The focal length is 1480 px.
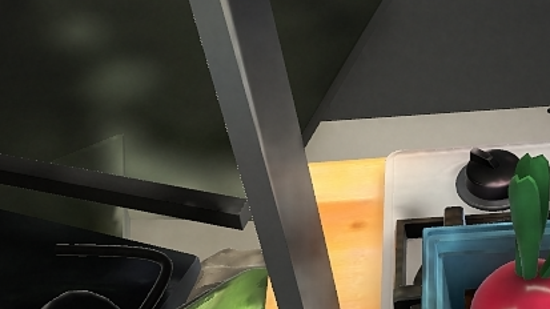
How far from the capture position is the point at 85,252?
5.099ft

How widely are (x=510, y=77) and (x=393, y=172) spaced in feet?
3.108

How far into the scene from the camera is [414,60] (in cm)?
190.4

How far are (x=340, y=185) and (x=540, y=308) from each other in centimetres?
33.5

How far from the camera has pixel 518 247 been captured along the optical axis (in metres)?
0.628

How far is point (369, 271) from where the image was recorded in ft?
2.930

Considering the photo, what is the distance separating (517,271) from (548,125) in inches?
45.92

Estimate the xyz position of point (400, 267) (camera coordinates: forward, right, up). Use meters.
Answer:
(0.856, 0.073, -0.065)

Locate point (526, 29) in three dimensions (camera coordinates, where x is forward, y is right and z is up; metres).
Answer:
(1.914, 0.327, 0.162)

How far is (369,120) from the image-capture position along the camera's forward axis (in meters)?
1.837

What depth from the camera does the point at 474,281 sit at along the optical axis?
68.5 centimetres

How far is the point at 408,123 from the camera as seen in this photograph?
1.822 m

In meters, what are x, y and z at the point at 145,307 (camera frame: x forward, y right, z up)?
(1.481, -0.129, -0.152)

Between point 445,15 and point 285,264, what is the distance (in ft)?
4.523

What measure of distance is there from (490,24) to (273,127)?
136.8 centimetres

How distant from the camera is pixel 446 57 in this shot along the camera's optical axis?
6.226ft

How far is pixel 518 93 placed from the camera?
1.826 metres

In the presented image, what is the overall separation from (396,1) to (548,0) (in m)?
0.203
